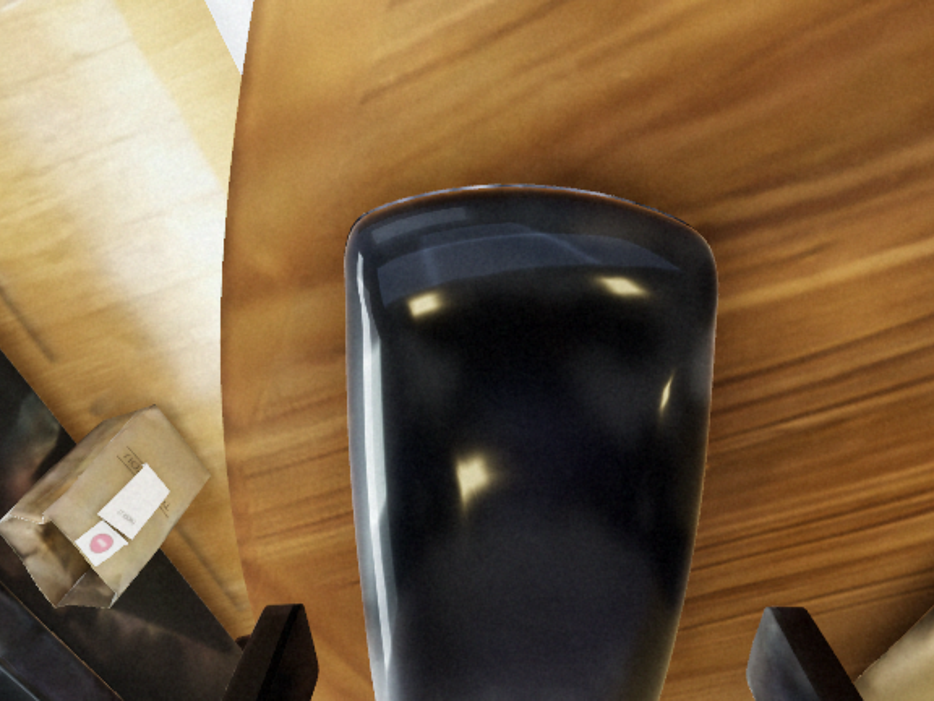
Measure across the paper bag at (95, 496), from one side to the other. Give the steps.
True size ~ 27.5 cm
Edges: (60, 460), (153, 554)
Apparent size = sqrt((153 - 60)**2 + (554 - 460)**2) = 132 px
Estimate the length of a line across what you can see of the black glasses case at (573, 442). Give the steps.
True size ~ 5.7 cm
Edges: (349, 442), (708, 442)
Apparent size = 708 - 349 = 359 px
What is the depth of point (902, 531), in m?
0.126
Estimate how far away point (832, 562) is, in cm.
13.0
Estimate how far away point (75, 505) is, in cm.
92.1
